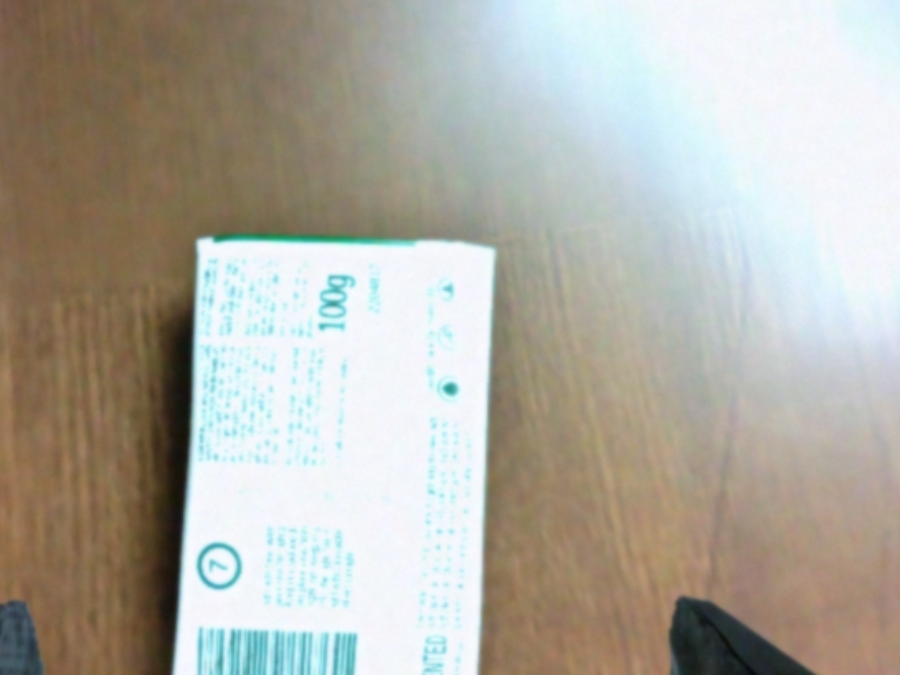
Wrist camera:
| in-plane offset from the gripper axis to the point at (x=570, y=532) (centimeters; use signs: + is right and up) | (4.3, -2.1) |
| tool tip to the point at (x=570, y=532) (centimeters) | 7.3 |
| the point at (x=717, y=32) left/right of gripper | right |
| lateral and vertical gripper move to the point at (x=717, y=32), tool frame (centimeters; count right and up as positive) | (8.0, 7.5) |
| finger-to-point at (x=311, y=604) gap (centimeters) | 3.1 |
